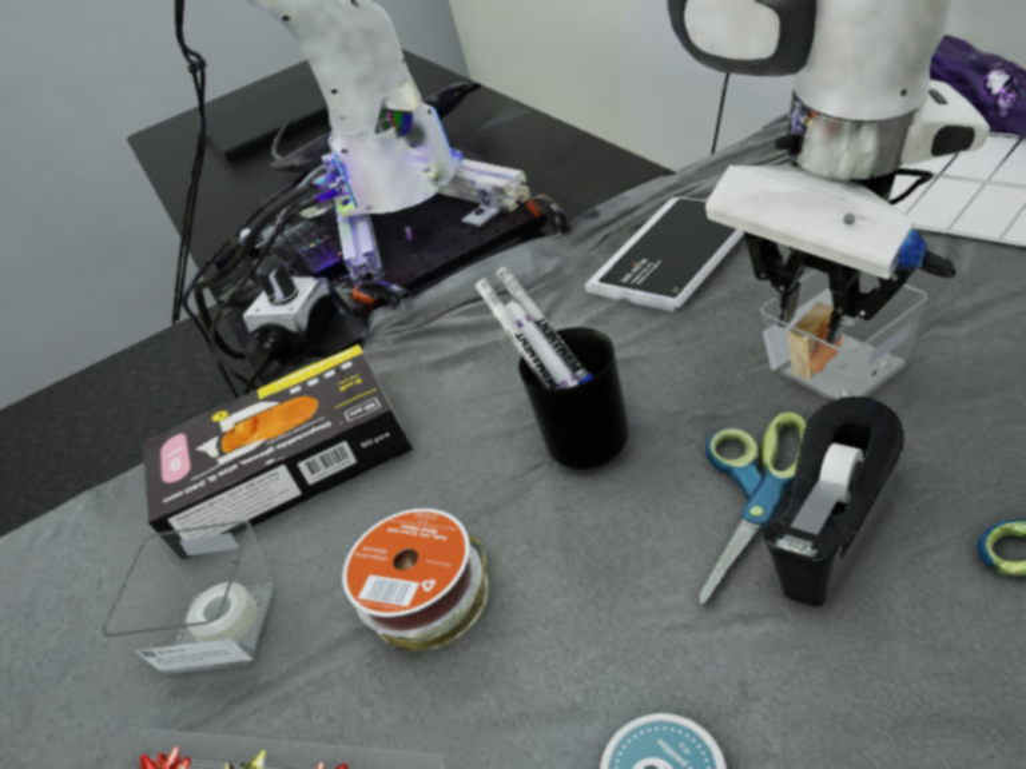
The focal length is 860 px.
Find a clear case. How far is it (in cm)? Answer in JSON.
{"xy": [197, 564], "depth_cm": 74.3}
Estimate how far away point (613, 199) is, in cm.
111.3
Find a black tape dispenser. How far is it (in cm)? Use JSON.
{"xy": [835, 470], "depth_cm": 62.0}
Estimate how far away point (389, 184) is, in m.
1.095
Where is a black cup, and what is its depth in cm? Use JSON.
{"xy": [600, 415], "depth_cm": 72.0}
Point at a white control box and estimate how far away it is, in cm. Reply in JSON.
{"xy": [274, 326], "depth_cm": 102.6}
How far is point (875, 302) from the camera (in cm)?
67.5
